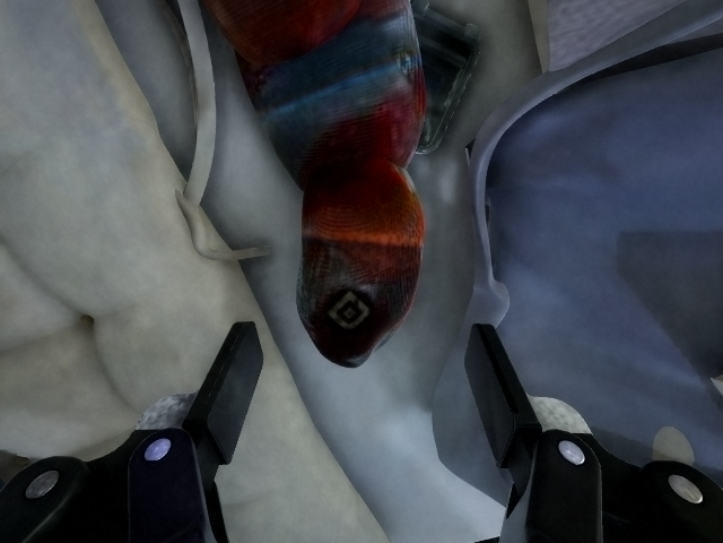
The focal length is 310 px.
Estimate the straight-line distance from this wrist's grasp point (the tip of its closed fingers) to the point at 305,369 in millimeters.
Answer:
112

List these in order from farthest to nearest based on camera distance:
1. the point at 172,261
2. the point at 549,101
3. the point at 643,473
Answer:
the point at 172,261
the point at 549,101
the point at 643,473

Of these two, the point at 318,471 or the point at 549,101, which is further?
the point at 318,471

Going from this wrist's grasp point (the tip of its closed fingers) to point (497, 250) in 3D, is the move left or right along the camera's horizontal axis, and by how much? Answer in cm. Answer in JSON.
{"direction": "right", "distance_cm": 7.1}

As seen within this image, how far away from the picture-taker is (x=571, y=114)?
108 millimetres

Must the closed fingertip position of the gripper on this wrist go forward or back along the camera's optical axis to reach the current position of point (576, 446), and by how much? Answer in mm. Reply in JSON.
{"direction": "back", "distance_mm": 51}

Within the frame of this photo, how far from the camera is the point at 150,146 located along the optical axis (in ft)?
0.425

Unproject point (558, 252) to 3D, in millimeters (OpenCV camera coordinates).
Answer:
(88, -8, 137)

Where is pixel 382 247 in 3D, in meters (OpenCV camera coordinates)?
(0.008, -0.010, 0.121)

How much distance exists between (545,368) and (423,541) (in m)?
0.203

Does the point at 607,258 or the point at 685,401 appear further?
the point at 685,401

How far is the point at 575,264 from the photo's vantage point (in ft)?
0.440

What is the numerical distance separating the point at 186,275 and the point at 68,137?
6.3 cm

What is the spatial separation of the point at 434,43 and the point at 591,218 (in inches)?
4.08

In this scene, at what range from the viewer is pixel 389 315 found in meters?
0.130

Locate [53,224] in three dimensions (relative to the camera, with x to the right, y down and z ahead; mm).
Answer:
(-116, -18, 116)

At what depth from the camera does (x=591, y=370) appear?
0.568 feet

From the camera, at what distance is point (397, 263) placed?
0.123 m

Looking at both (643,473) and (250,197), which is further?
(250,197)

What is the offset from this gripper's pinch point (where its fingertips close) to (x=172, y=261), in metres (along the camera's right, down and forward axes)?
(-0.083, -0.025, 0.016)

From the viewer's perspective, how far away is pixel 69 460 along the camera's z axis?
6.3 cm

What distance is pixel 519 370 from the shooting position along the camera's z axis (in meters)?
0.194

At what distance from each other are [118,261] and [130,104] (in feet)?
0.207

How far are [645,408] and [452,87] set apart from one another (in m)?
0.198

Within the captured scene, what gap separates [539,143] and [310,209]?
0.097 metres

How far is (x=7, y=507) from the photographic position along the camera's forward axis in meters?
0.057

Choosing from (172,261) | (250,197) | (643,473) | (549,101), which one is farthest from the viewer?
(250,197)
